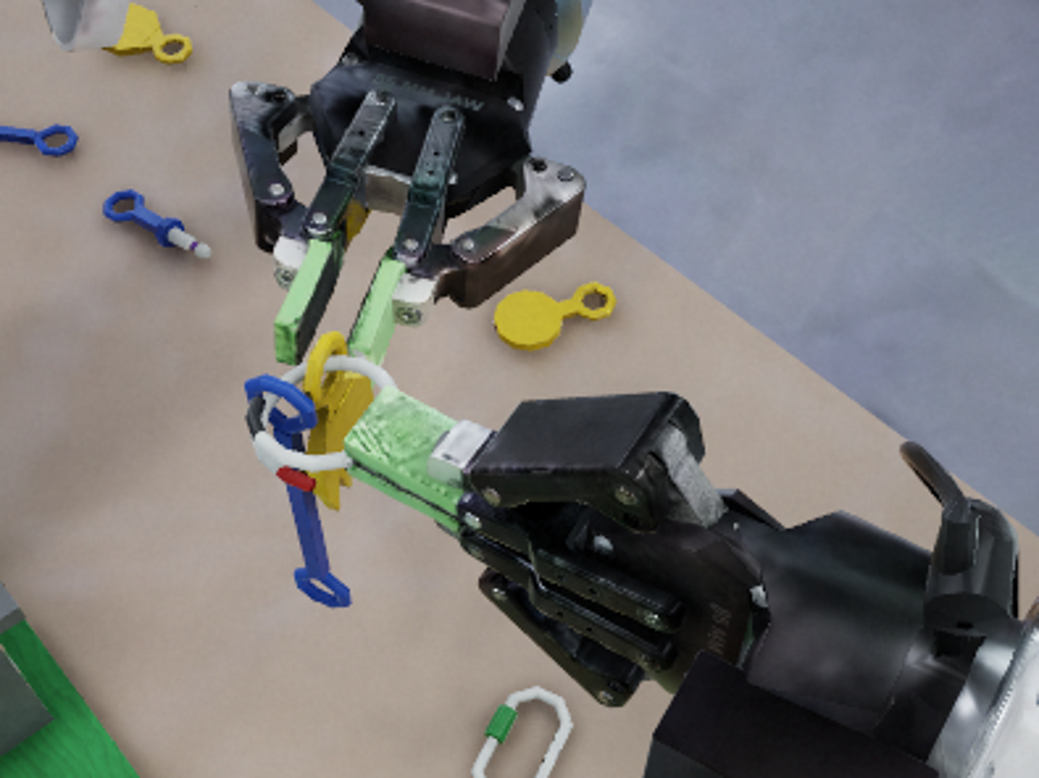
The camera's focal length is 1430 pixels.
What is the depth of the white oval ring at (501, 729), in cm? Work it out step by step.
Physical size ≈ 3.4 cm
Edge pixels: (485, 730), (554, 764)
Apparent size = √((554 - 485)² + (764 - 730)²) = 77 px
Distance from the camera = focal length · physical size / apparent size = 1430 · 3.4 / 77 = 63.1 cm
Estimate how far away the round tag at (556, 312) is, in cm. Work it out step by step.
Physical size ≈ 6.8 cm
Edge pixels: (494, 328), (615, 298)
Apparent size = √((615 - 494)² + (328 - 298)²) = 125 px
Distance from the camera = focal length · physical size / apparent size = 1430 · 6.8 / 125 = 77.8 cm
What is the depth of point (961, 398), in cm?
179.9
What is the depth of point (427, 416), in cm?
39.9
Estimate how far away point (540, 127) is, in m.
2.034
